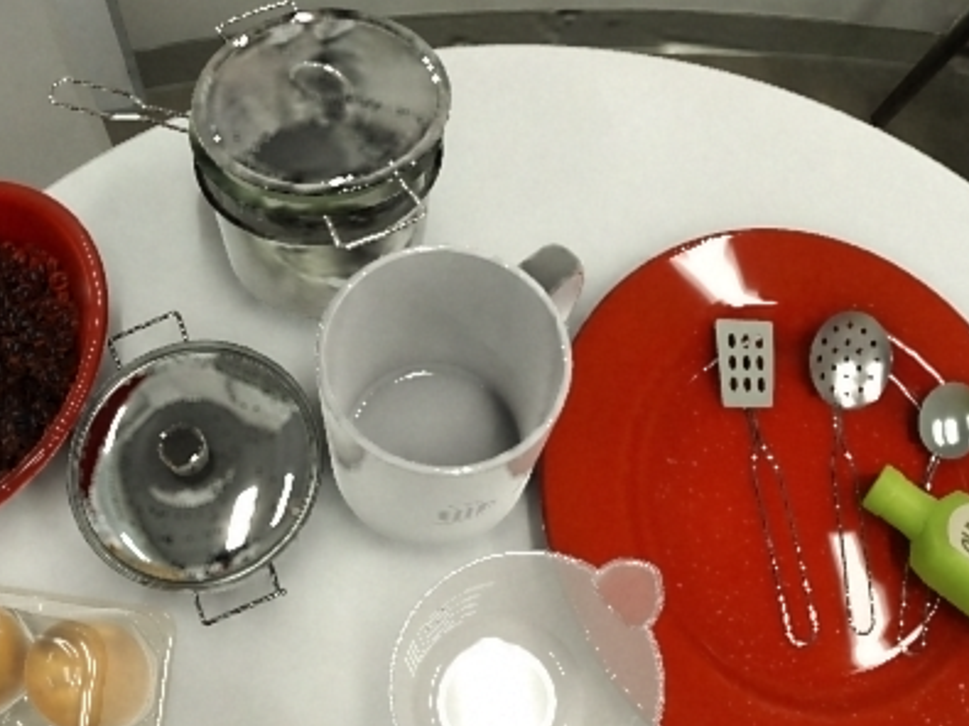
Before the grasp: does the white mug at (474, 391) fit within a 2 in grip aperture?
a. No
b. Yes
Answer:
a. No
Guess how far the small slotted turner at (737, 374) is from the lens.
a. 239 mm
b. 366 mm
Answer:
b. 366 mm
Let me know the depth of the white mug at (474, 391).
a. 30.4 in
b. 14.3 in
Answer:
b. 14.3 in
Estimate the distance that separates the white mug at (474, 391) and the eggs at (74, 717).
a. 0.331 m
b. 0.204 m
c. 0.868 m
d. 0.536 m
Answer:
b. 0.204 m
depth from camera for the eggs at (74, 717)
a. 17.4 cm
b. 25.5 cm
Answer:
b. 25.5 cm
